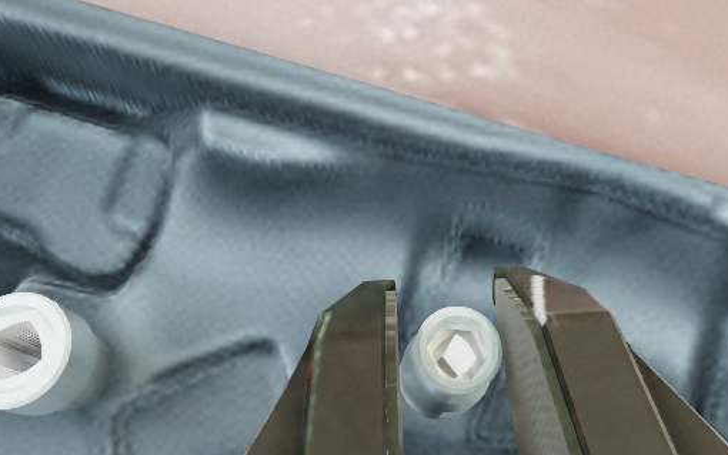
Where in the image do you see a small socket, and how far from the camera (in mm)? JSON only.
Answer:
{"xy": [430, 378], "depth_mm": 93}

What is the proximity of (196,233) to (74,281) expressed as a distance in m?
0.023

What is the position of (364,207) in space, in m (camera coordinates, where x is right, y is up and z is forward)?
(0.000, 0.003, 0.126)

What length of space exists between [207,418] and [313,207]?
0.039 meters

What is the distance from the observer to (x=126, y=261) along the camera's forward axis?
0.132 meters

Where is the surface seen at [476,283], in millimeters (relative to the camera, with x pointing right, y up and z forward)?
(20, -10, 130)

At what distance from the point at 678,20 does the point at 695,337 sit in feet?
0.225

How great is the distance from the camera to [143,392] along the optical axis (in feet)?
0.410

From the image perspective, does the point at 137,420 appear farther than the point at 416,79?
No

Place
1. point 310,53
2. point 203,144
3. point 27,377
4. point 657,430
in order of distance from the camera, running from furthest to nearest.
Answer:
point 310,53 → point 203,144 → point 27,377 → point 657,430

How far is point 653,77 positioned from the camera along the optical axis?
0.477ft

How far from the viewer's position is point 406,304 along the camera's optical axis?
0.418 feet

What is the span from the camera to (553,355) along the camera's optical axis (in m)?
0.069

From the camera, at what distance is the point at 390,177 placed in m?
0.122

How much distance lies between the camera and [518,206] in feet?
0.395

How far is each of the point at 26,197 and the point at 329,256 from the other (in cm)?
5.5

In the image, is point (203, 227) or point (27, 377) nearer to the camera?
point (27, 377)

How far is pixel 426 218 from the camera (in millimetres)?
124
